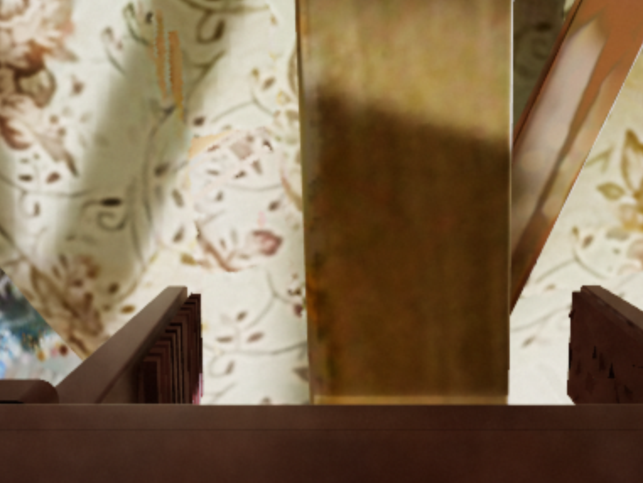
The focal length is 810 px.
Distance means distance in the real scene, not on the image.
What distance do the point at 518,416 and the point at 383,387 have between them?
0.08 m

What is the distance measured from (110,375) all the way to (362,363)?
53 millimetres

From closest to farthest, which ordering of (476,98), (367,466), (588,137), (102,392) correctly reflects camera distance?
(367,466) < (102,392) < (476,98) < (588,137)

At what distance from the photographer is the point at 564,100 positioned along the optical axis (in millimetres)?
390

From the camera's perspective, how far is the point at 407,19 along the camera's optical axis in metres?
0.14

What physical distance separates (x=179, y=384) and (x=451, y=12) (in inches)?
2.99

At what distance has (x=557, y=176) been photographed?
0.40 meters

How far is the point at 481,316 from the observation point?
0.14 meters

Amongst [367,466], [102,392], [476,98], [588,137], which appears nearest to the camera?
[367,466]

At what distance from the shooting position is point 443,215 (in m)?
0.14

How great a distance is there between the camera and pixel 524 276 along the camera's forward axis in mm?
405

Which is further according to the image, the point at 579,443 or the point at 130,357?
the point at 130,357

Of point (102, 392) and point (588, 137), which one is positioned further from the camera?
point (588, 137)

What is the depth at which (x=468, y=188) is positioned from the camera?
0.14 m

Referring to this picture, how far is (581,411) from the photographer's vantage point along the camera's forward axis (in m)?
0.07

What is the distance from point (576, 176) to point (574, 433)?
13.94 inches

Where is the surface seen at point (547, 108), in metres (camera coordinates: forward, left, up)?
(0.391, -0.109, 0.064)

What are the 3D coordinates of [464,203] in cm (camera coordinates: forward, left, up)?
(14.1, -2.5, 0.7)

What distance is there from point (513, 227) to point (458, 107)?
0.27 metres

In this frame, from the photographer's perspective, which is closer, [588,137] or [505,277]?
[505,277]

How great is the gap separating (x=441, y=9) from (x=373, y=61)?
0.046 feet

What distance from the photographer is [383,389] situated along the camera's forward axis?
0.15 meters

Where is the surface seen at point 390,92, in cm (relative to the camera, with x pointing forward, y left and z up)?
(13.8, -1.2, 2.5)
